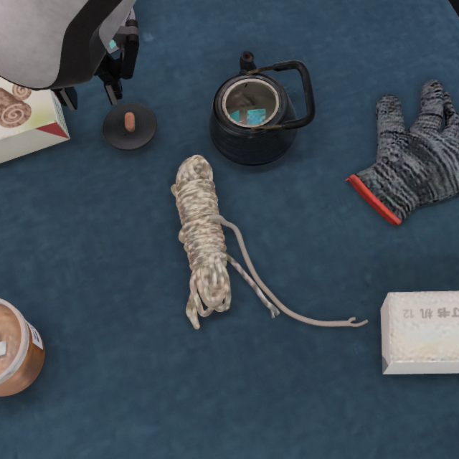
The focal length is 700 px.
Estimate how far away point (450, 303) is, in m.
0.634
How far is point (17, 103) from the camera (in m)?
0.759
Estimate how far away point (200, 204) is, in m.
0.704
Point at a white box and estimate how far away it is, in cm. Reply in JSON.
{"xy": [424, 325], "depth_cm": 62.8}
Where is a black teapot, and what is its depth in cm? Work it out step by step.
Location: (229, 100)
Edges: (252, 166), (271, 66)
Span in the image = sqrt((271 - 252)^2 + (166 - 66)^2) = 102 px
Physical span ≈ 10.8 cm
Depth = focal length * physical span / span in the image = 700 * 10.8 / 102 = 74.1 cm
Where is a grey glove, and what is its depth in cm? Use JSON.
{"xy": [412, 172], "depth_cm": 73.2}
